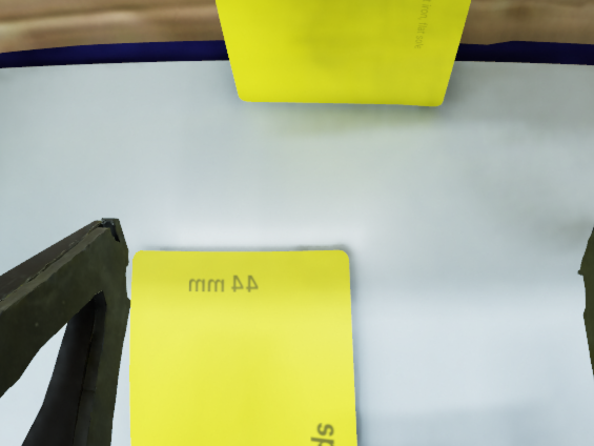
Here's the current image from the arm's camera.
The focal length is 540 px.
quick q: the yellow card at (x=258, y=362) farther from cam than pixel (x=152, y=69)? Return a boolean. false
Which of these two is further from the camera: pixel (x=228, y=231), pixel (x=106, y=238)? pixel (x=228, y=231)
What's the length of the vector from pixel (x=106, y=238) to the yellow card at (x=258, y=362)? 0.092 metres
quick check: pixel (x=103, y=228) or pixel (x=242, y=339) closer to cam? pixel (x=103, y=228)
Can you tell how far pixel (x=185, y=312) is from the camera? 0.180 metres
